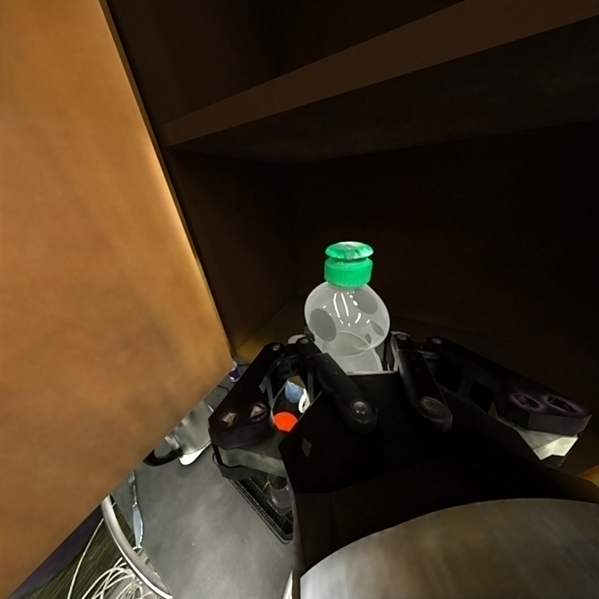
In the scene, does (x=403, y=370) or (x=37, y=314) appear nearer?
(x=403, y=370)

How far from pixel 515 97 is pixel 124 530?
2180 mm

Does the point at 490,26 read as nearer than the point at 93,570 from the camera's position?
Yes

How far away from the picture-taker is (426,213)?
334mm

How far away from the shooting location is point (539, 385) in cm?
7.4

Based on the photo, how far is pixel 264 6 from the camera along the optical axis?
282mm

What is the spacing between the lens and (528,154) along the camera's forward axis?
0.824ft

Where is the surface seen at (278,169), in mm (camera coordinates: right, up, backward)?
(-46, 279, -385)

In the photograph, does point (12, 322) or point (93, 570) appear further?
point (93, 570)

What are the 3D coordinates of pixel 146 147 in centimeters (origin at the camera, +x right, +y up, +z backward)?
(-15.9, 15.8, -18.6)

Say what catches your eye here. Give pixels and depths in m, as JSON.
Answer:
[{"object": "silver table knife", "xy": [137, 519], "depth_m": 0.534}, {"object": "black dish rack", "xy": [291, 536], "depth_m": 0.443}]

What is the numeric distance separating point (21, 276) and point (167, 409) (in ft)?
0.72

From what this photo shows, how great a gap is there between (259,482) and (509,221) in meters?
0.90

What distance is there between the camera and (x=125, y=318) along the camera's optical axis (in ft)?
0.66

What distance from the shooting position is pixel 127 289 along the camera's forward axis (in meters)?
0.20

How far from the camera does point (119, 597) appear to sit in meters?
0.89

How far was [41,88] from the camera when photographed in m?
0.13

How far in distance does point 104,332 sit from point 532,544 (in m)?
0.28
